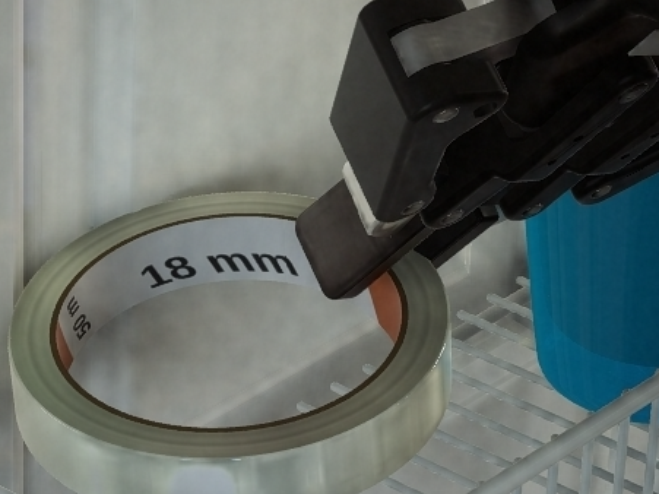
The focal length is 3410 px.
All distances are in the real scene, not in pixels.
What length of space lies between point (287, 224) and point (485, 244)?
152 mm

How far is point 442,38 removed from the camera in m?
0.687

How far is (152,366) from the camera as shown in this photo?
824mm

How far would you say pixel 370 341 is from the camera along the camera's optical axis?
906 millimetres

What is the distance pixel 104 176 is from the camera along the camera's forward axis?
0.790m

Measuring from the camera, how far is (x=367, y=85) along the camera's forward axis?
27.54 inches

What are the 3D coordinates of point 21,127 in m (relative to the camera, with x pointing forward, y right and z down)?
(0.757, -0.068, -0.026)

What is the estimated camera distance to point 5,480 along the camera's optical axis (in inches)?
31.02

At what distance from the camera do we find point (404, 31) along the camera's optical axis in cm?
68.5

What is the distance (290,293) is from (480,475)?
123mm

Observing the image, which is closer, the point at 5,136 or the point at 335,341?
the point at 5,136

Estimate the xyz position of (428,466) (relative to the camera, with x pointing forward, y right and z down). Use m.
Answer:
(0.841, 0.024, 0.054)

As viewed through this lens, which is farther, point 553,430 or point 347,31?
point 553,430

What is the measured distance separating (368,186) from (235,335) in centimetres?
13.1

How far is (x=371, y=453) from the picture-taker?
0.732 meters

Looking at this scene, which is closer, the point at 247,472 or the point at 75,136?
the point at 247,472
